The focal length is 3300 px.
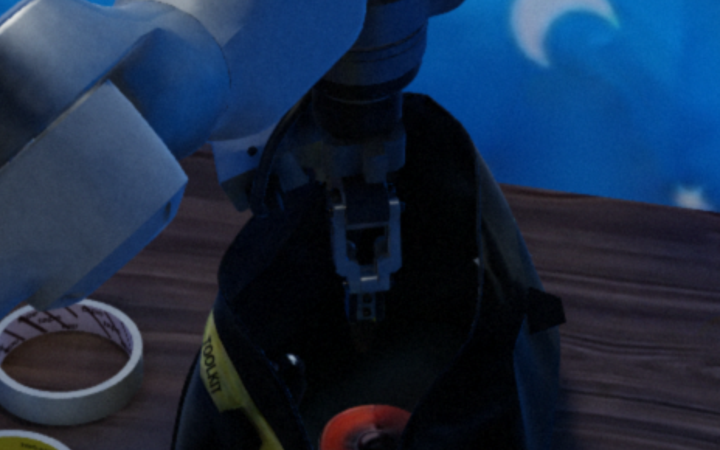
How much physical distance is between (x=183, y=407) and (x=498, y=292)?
21.4cm

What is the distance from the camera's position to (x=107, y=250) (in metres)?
1.377

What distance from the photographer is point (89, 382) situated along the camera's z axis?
2060 millimetres

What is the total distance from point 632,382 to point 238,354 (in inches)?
11.93

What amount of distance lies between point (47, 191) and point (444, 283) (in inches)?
29.14

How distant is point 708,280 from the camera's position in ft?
7.029

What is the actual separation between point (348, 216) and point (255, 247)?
16.6cm

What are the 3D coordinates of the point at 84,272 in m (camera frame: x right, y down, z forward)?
(-0.115, 0.020, 1.380)

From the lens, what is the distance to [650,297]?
2.128 meters

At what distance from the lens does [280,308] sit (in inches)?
82.79

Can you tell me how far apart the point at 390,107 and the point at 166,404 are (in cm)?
33.9

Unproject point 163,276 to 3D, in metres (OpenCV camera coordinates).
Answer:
(-0.127, 0.034, 2.142)

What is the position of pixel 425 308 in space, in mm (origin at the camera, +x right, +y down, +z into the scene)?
(42, 53, 2099)

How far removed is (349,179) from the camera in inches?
71.00

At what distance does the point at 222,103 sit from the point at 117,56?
0.289 feet

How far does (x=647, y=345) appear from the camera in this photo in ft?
6.859

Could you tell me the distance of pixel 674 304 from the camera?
2122mm

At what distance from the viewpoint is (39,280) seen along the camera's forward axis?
54.44 inches
